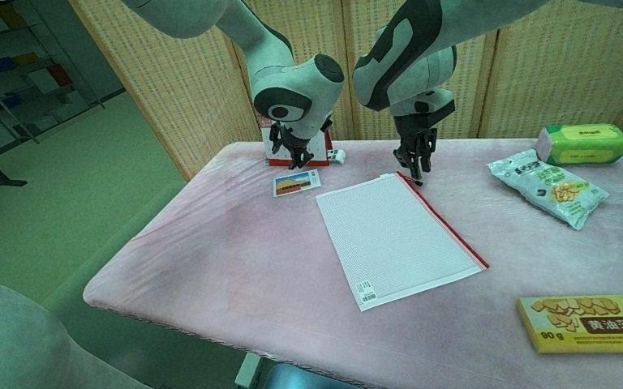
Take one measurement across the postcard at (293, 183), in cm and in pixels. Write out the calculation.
True size: about 14.2 cm
Edge pixels: (273, 188), (319, 177)
Apparent size = sqrt((319 - 273)^2 + (188 - 177)^2) = 47 px
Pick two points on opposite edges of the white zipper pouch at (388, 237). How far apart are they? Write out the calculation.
True size: about 24.8 cm
Edge pixels: (338, 256), (441, 217)
Apparent size = sqrt((441 - 338)^2 + (256 - 217)^2) = 110 px
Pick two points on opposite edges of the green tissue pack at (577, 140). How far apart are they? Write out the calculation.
True size: about 9.8 cm
Edge pixels: (577, 124), (579, 164)
Apparent size = sqrt((579 - 577)^2 + (164 - 124)^2) = 40 px
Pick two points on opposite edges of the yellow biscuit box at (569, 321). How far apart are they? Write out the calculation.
True size: about 8.4 cm
Edge pixels: (569, 296), (569, 352)
Apparent size = 352 - 296 = 56 px
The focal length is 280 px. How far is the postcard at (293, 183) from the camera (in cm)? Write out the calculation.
Distance from the camera = focal length * true size / apparent size = 280 * 14.2 / 47 = 84.6 cm
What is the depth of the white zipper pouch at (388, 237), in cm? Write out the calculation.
Distance from the camera = focal length * true size / apparent size = 280 * 24.8 / 110 = 63.1 cm
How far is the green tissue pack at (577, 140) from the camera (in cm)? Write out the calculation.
Distance from the camera = focal length * true size / apparent size = 280 * 9.8 / 40 = 68.6 cm
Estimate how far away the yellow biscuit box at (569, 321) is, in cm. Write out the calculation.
Distance from the camera = focal length * true size / apparent size = 280 * 8.4 / 56 = 42.0 cm
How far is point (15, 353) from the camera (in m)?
0.148
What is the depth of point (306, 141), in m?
0.678
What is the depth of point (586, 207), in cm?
55.0
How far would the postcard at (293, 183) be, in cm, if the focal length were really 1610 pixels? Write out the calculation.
Distance from the camera = focal length * true size / apparent size = 1610 * 14.2 / 47 = 486.4 cm
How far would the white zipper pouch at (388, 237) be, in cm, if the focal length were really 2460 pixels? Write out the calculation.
Distance from the camera = focal length * true size / apparent size = 2460 * 24.8 / 110 = 554.6 cm
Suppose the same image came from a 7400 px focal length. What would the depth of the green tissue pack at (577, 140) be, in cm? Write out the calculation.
Distance from the camera = focal length * true size / apparent size = 7400 * 9.8 / 40 = 1813.0 cm
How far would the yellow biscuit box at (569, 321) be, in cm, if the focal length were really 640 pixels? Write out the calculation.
Distance from the camera = focal length * true size / apparent size = 640 * 8.4 / 56 = 96.0 cm
